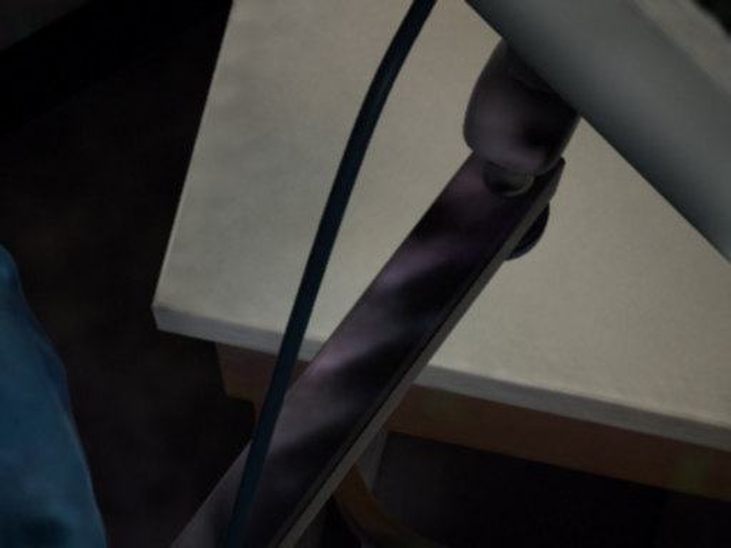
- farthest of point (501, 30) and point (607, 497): point (607, 497)
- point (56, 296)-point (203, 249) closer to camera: point (203, 249)
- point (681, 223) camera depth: 0.613 m
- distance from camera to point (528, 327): 0.602 m
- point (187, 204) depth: 0.612 m
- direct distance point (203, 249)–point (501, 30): 0.233 m
